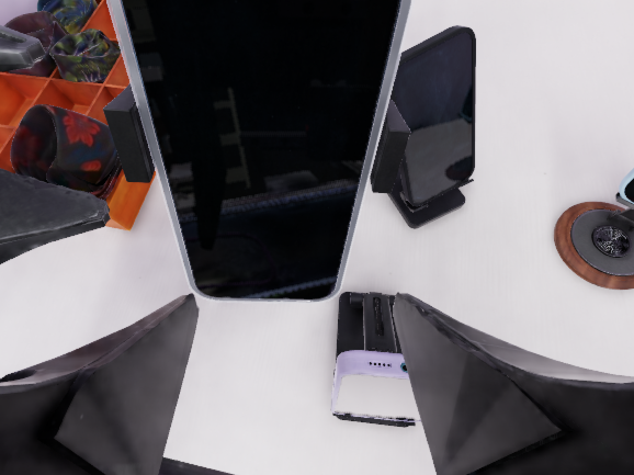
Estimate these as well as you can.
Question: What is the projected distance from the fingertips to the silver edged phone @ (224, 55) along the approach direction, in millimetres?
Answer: It's 18 millimeters.

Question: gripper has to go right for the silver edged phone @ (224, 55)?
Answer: nope

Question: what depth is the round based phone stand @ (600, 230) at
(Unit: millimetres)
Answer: Depth: 344 millimeters.

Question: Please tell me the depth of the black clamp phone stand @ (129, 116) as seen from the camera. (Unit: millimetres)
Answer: 99 millimeters from the camera.

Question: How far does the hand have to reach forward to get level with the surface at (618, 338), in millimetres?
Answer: Roughly 61 millimeters ahead of the tips.

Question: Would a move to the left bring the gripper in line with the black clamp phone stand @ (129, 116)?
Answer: yep

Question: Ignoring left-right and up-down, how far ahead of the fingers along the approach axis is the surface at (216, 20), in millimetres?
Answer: Close to 18 millimeters.

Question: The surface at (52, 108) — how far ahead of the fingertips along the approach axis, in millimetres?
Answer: Something like 248 millimeters.

